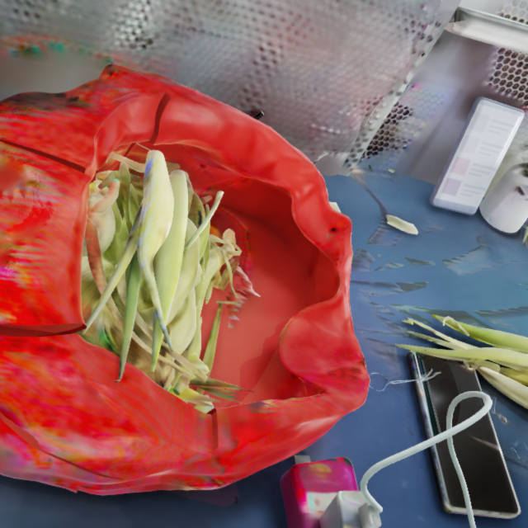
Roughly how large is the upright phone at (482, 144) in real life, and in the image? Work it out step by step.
Real size ≈ 16.3 cm
Edges: (452, 211), (502, 103)
Size in pixels = √((502 − 452)² + (211 − 103)²) = 119 px
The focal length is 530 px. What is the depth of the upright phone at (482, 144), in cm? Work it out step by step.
Distance from the camera = focal length × real size / size in pixels = 530 × 16.3 / 119 = 72.6 cm
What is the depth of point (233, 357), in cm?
50.7
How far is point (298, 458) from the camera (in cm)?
46.0
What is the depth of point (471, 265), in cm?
73.2
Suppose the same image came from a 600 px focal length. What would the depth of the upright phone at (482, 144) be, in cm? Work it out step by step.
Distance from the camera = focal length × real size / size in pixels = 600 × 16.3 / 119 = 82.2 cm
